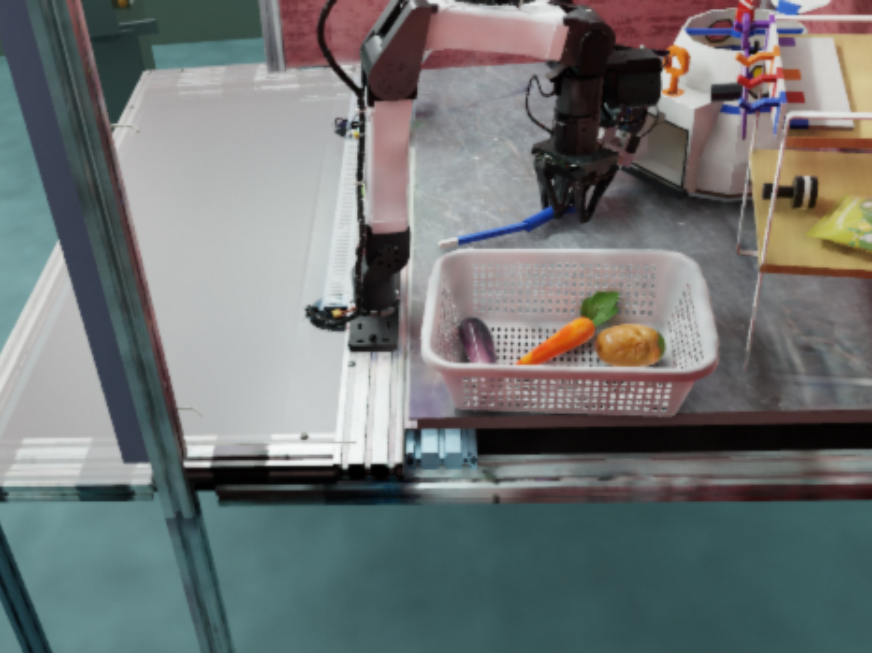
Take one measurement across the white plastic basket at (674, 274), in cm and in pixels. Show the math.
True span ≈ 35.7 cm
Edges: (421, 333), (718, 333)
Span in pixels = 718 - 421 = 297 px
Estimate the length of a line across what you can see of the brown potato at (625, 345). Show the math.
True span ≈ 8.9 cm
Edges: (595, 345), (665, 345)
Span in pixels = 665 - 595 = 70 px
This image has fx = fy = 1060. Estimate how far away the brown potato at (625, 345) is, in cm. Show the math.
Depth = focal length · true span / span in pixels = 1060 · 8.9 / 70 = 134.8 cm
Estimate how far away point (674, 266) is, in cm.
142.9
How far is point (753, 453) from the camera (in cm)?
133.6
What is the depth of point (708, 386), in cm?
137.0
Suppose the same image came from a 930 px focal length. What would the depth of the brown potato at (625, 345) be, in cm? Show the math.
Depth = focal length · true span / span in pixels = 930 · 8.9 / 70 = 118.2 cm
